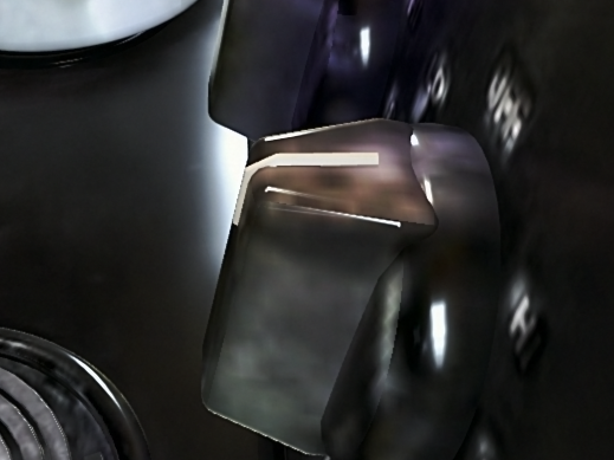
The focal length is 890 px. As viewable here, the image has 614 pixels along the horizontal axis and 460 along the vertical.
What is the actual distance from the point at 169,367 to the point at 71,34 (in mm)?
271

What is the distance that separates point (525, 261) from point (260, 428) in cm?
5.0

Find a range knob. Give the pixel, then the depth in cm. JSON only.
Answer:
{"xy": [323, 72], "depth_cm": 16.2}

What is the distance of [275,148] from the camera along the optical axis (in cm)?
11.0

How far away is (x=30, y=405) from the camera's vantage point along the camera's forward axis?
37.0cm

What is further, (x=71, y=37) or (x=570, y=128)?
(x=71, y=37)

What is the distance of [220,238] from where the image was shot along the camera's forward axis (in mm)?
465

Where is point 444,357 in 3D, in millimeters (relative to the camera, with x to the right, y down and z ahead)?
(16, 15, 101)

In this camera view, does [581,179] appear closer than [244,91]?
Yes

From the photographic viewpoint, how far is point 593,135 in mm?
87

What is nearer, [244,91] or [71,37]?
[244,91]

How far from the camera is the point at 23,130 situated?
1.791 ft

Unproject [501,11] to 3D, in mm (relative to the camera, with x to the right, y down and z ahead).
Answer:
(24, -28, 114)

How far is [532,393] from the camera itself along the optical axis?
91 mm

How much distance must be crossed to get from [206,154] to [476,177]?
423 mm

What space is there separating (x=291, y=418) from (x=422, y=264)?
0.036m

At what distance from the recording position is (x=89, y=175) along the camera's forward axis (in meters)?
0.510

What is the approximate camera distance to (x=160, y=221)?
1.564 feet
